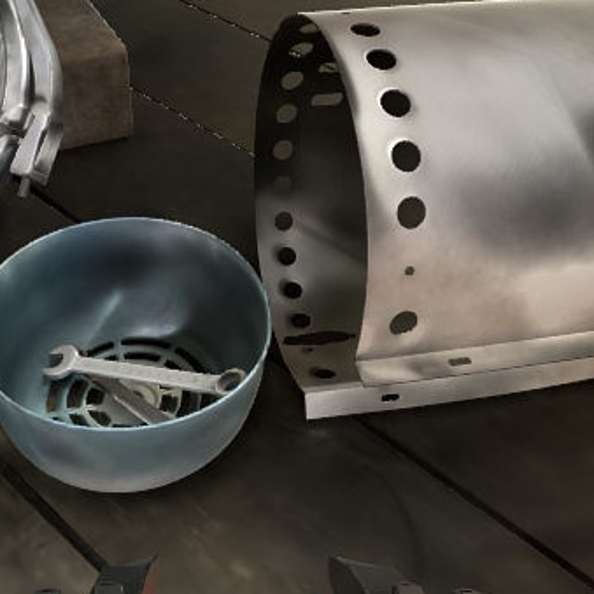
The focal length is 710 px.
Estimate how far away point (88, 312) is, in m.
0.408
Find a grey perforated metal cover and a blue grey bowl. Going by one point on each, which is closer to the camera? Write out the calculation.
Grey perforated metal cover: pixel (484, 151), depth ≈ 26.8 cm
Blue grey bowl: pixel (130, 281), depth ≈ 40.4 cm
Depths: 26.8 < 40.4
Closer to the camera: grey perforated metal cover
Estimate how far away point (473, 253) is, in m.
0.276
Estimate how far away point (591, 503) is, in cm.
35.3
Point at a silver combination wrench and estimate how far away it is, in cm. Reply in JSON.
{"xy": [121, 368], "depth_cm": 36.4}
